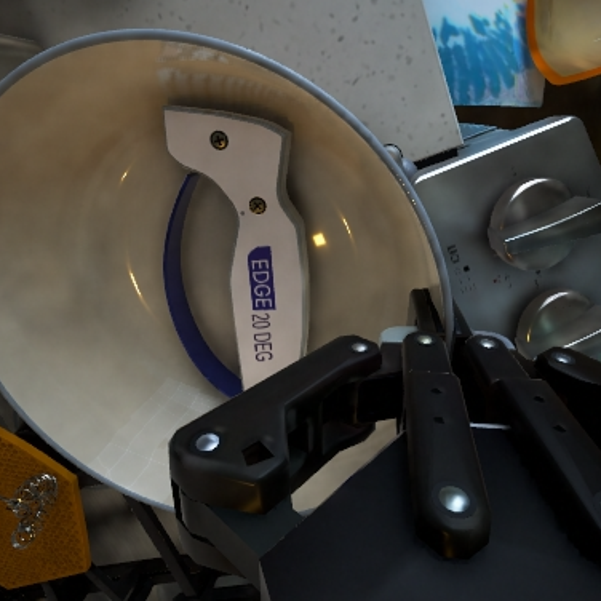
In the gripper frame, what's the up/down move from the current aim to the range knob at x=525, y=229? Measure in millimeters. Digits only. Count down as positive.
-14
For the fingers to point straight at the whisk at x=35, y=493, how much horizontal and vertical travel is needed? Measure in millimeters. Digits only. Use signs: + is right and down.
[-259, 190]
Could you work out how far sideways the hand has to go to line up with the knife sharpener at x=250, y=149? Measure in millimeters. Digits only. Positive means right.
-69
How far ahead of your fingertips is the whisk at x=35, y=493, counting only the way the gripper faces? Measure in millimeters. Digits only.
82
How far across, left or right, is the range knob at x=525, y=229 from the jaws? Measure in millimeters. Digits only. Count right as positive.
59
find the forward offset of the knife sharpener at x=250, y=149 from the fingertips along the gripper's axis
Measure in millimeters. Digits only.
25
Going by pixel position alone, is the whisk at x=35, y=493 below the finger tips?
yes
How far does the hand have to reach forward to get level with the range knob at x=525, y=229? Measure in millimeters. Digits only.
70
